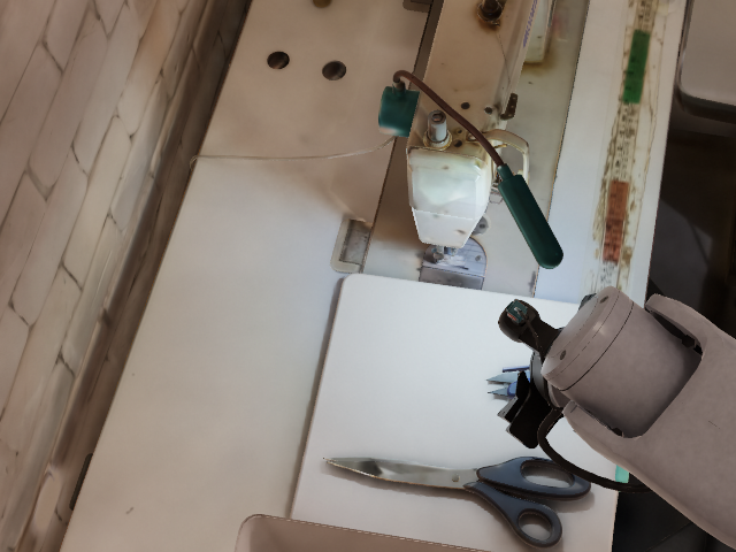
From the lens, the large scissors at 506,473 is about 1.107 meters away.
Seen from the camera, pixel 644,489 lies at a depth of 0.878 meters.
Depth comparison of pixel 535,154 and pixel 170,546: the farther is pixel 535,154.
